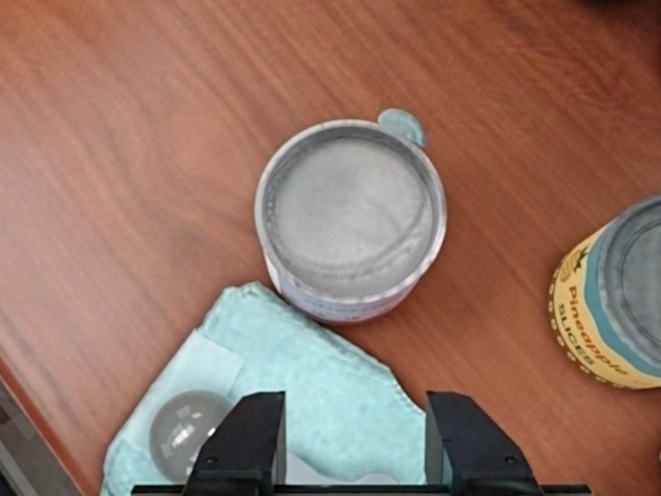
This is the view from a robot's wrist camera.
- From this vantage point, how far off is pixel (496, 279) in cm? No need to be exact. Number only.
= 30
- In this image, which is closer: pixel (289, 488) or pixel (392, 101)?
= pixel (289, 488)
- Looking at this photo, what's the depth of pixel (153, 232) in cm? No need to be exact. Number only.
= 30
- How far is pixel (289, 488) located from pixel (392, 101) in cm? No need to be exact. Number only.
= 20
